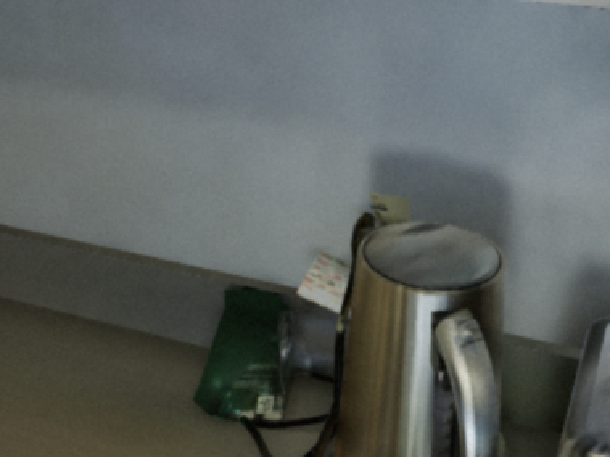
Distance of the spot at pixel (86, 47) from the lens? A rough figure will do.
=> ~90 cm
Tell me the distance between the silver electric kettle at pixel (420, 409) and the power cord at pixel (316, 454). A rough figure will do.
=> ~11 cm
Give me the range from the camera to the dark green bag at pixel (261, 351). A rough figure will do.
=> ~89 cm
Please estimate how far the dark green bag at pixel (261, 351) lies from the spot at pixel (26, 261). A rough figure will do.
=> ~35 cm
Please determine whether the power cord at pixel (316, 454) is closer to the camera than the spot at pixel (208, 449).
=> yes
So how far away from us is the silver electric kettle at pixel (420, 409) in this picture? A rough figure will do.
=> ~65 cm
Compared to the spot at pixel (280, 111), how much farther from the lens is the spot at pixel (26, 261)? A rough figure will do.
=> ~23 cm
